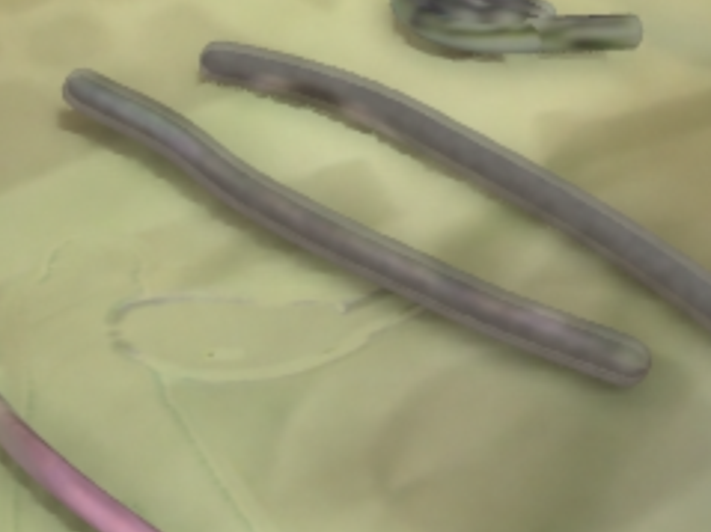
Input: Pick the nearer of the small dark plant bud at (x=438, y=7) and point (x=614, y=432). Format: JSON
Output: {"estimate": "point (x=614, y=432)"}
Input: Point (x=75, y=185) — depth? In millimeters, please. Format: JSON
Output: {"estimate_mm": 714}
Input: What depth does the camera see point (x=507, y=384) at? In millimeters, please. Format: JSON
Output: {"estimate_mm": 644}
Input: Which is the far one, point (x=153, y=381) or point (x=99, y=16)? Format: JSON
Output: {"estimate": "point (x=99, y=16)"}
